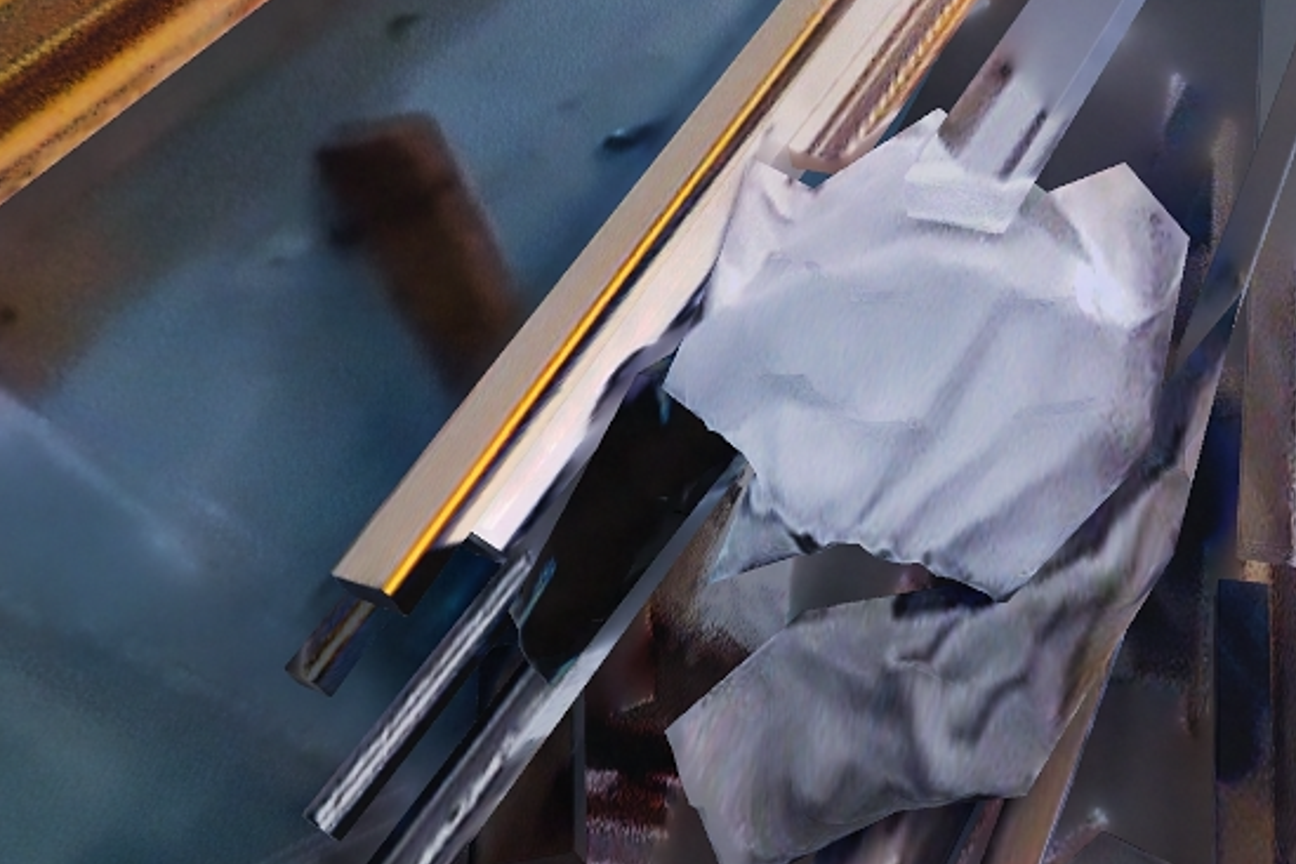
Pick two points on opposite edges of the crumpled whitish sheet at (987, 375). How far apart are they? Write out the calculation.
True span ≈ 25.9 cm
Opposite edges: (690, 321), (1156, 407)
Apparent span = √((1156 - 690)² + (407 - 321)²) = 474 px
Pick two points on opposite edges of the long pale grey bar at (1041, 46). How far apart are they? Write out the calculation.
True span ≈ 6.4 cm
Opposite edges: (1011, 28), (1095, 80)
Apparent span = √((1095 - 1011)² + (80 - 28)²) = 99 px
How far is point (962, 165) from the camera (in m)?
0.649
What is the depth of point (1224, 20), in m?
1.416
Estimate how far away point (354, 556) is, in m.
0.611
